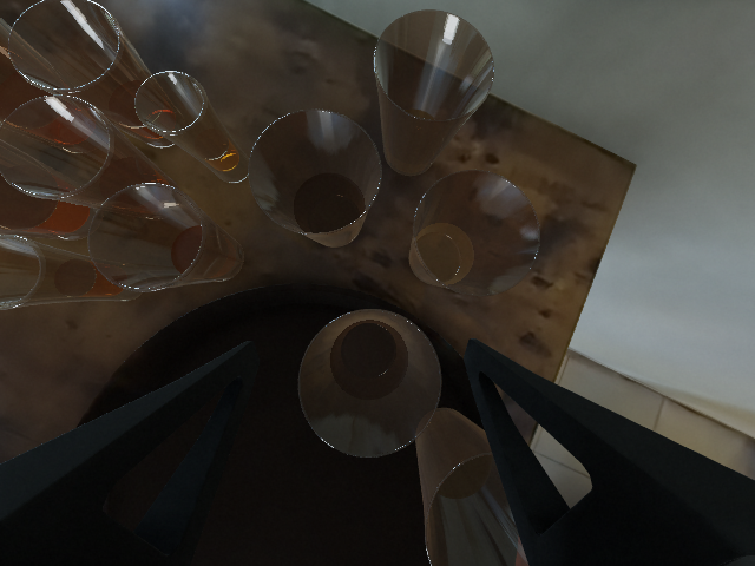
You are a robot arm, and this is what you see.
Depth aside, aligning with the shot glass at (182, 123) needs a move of 136mm left and 103mm up.
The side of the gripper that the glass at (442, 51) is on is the right.
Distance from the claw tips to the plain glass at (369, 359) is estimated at 68mm.
